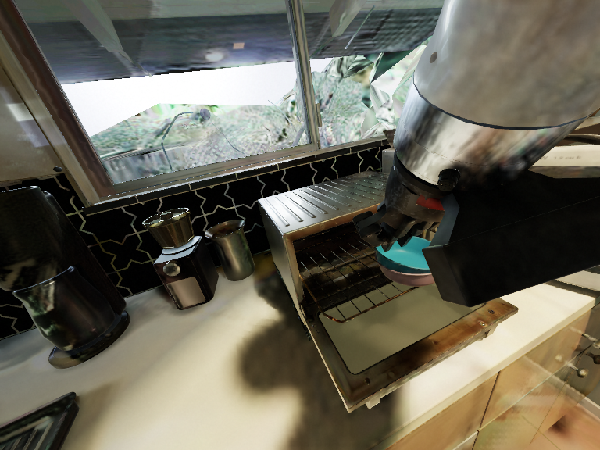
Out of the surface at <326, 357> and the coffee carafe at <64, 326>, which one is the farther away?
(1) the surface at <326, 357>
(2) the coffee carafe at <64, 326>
2

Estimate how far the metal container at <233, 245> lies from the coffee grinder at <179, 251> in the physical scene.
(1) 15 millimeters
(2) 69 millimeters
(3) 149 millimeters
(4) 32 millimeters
3

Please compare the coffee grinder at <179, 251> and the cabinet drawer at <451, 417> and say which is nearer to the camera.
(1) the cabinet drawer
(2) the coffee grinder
1

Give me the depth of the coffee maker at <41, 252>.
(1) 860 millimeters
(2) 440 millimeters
2

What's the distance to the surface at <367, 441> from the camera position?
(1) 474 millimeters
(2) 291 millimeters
2

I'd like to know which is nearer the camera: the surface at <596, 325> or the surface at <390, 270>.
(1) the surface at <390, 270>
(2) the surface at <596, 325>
1

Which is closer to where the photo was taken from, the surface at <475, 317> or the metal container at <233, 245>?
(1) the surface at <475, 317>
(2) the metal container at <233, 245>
1

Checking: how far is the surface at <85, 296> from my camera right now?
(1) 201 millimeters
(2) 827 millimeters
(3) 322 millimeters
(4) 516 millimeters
4

